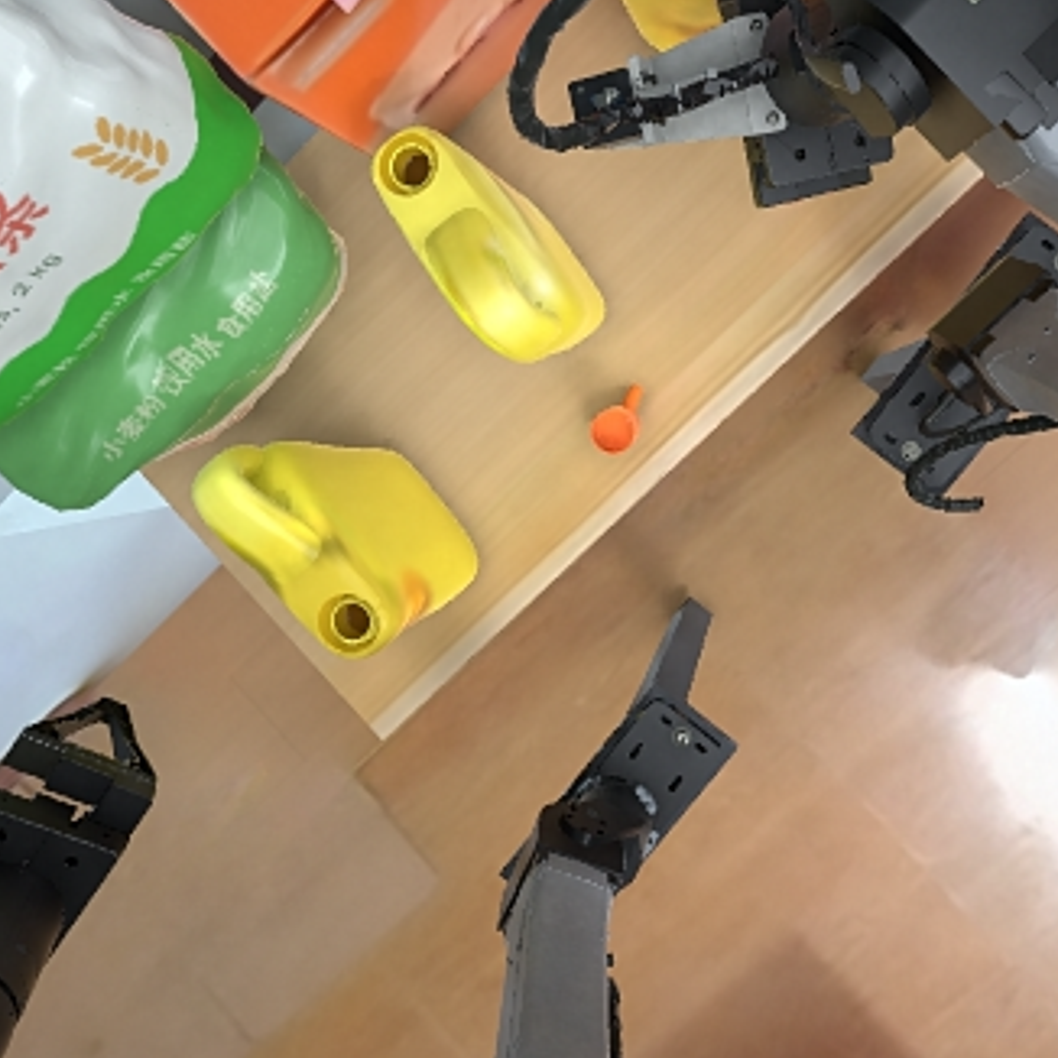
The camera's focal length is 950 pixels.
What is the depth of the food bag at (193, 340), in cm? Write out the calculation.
Actual size ≈ 25.4 cm
Opposite edges: (36, 499), (318, 214)
Size in pixels = √((318 − 36)² + (499 − 214)²) = 401 px
Depth = focal length × actual size / size in pixels = 950 × 25.4 / 401 = 60.2 cm
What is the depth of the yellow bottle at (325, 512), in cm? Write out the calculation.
Actual size ≈ 15.3 cm
Opposite edges: (263, 448), (425, 616)
Size in pixels = √((425 − 263)² + (616 − 448)²) = 233 px
Depth = focal length × actual size / size in pixels = 950 × 15.3 / 233 = 62.4 cm
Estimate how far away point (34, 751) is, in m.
0.431
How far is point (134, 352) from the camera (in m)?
0.583
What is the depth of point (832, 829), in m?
1.466
